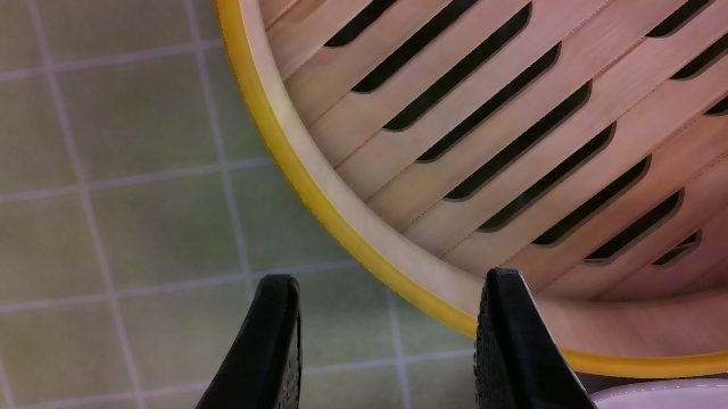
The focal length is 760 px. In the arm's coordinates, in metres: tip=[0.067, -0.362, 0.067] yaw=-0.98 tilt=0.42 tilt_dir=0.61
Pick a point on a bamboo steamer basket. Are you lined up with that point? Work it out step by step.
Bamboo steamer basket: pixel (383, 194)
Going straight down, the gripper lands at: (379, 166)
Gap right in the picture ≈ 0.001 m
Gap up in the picture ≈ -0.008 m
Picture right, in the arm's axes = (cos(yaw), sin(yaw)) = (cos(-0.98), sin(-0.98)) = (0.557, -0.830)
Picture up, in the arm's axes = (-sin(yaw), cos(yaw)) = (0.830, 0.557)
Move = gap right × picture right + gap up × picture up = 0.001 × (0.557, -0.830) + (-0.008) × (0.830, 0.557) = (-0.006, -0.005) m
Target = tip + move = (0.067, -0.362) + (-0.006, -0.005) = (0.061, -0.367) m
Length of the move = √((-0.006)² + (-0.005)²) = 0.008 m
Lined up (within 0.02 m)? 0.008 < 0.02, so yes
